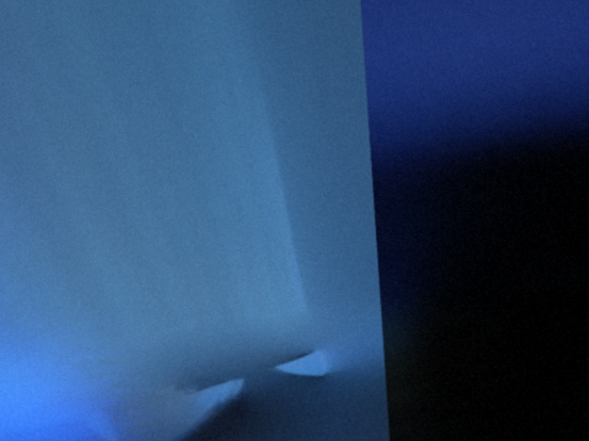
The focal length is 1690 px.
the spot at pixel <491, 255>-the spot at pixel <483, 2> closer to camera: spot at pixel <483, 2>
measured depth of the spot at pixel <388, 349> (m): 2.4
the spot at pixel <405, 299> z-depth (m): 2.2
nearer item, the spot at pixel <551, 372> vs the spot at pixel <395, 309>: spot at pixel <395, 309>
